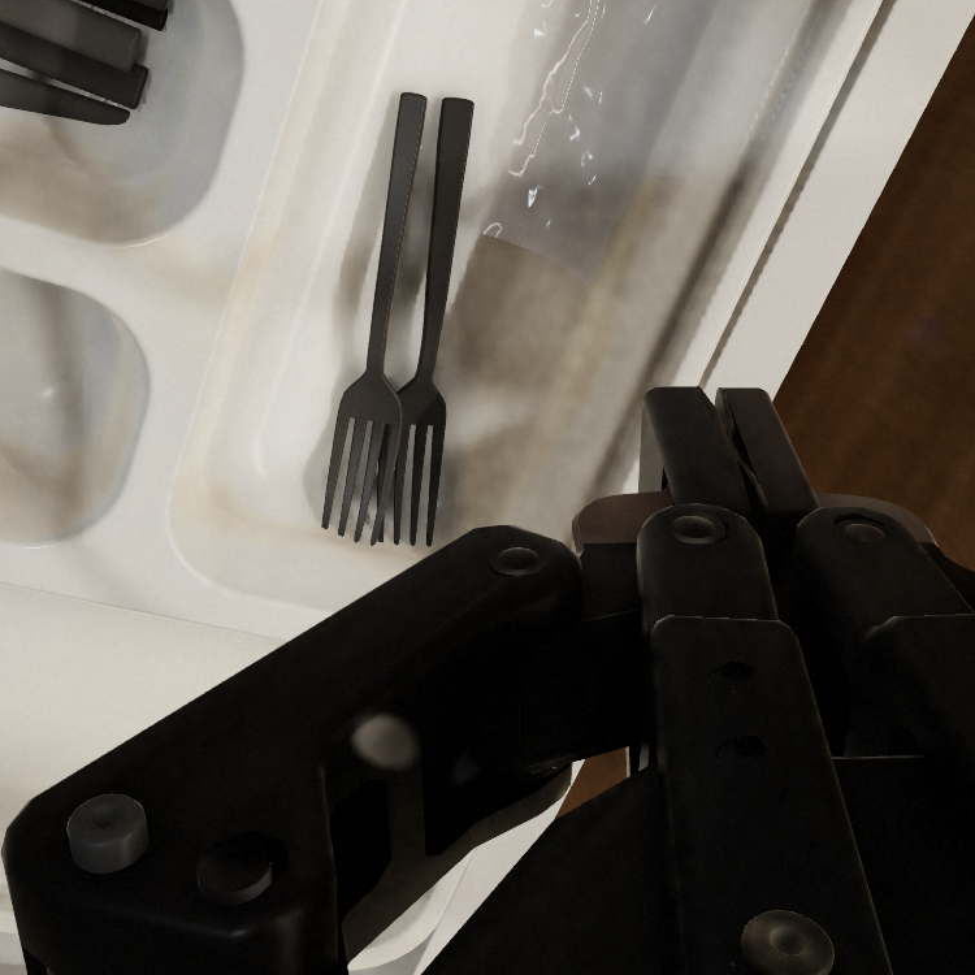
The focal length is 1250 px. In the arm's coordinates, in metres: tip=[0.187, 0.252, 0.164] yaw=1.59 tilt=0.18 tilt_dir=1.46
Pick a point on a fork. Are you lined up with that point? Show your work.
Fork: pixel (455, 134)
Going straight down, the gripper lands at: (524, 209)
Gap right in the image ≈ -0.016 m
Gap up in the image ≈ 0.016 m
Image right, in the arm's axes = (cos(yaw), sin(yaw)) = (cos(1.59), sin(1.59)) = (-0.019, 1.000)
Image up, in the arm's axes = (-sin(yaw), cos(yaw)) = (-1.000, -0.019)
Move = gap right · image right + gap up · image up = -0.016 · (-0.019, 1.000) + 0.016 · (-1.000, -0.019) = (-0.016, -0.016) m
Goal = tip + move = (0.187, 0.252) + (-0.016, -0.016) = (0.171, 0.236) m
Length of the move = √((-0.016)² + (-0.016)²) = 0.023 m
Lined up (within 0.02 m)? 0.023 ≥ 0.02, so no
